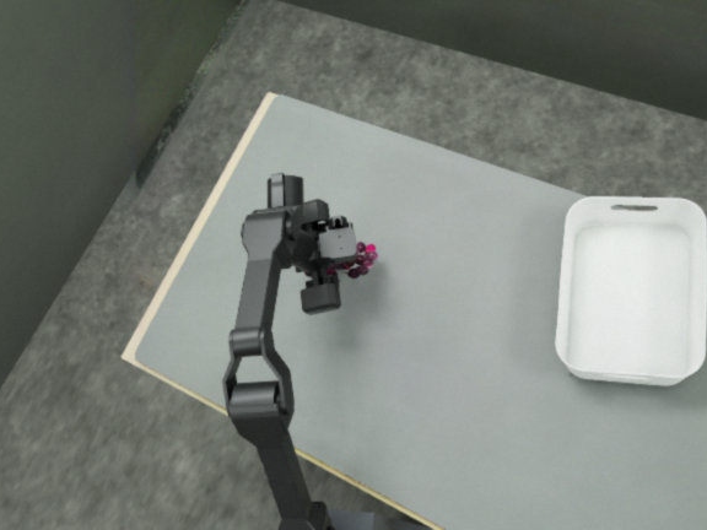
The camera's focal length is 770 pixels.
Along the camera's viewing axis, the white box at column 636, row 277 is one hundred twenty-six centimetres out.
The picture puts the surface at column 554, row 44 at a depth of two hundred fifteen centimetres.
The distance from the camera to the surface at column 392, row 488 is one hundred twenty-four centimetres.
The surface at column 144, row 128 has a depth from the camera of two hundred fifty-six centimetres.
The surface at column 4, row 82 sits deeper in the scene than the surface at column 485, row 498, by eighty-four centimetres.
